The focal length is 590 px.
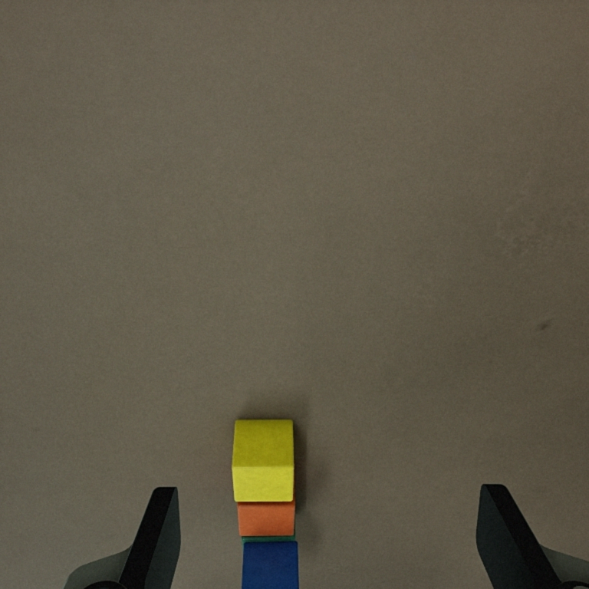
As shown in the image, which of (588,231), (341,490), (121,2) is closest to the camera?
(121,2)

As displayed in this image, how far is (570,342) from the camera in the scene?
1.506 ft

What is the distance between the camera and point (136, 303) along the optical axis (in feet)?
1.396

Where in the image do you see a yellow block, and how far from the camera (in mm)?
(264, 470), 472 mm

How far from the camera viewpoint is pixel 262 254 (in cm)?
40.1

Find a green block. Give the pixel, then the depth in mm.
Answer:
[255,538], 538 mm

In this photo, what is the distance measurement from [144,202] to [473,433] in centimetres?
35.1

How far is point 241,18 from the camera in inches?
12.08

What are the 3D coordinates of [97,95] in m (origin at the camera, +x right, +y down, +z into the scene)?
(-0.111, -0.112, 0.331)

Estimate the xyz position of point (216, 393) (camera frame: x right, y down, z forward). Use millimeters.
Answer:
(-65, 82, 488)

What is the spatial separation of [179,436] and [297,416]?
10.7 centimetres

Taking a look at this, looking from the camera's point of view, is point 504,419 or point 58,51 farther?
point 504,419

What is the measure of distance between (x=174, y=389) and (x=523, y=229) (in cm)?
29.4

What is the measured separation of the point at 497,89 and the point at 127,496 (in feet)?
1.600

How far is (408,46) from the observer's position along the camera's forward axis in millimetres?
317

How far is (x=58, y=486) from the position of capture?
1.857 ft

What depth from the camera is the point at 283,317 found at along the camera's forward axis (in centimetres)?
43.7

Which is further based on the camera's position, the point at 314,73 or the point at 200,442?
the point at 200,442

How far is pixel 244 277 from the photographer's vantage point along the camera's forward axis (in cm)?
41.3
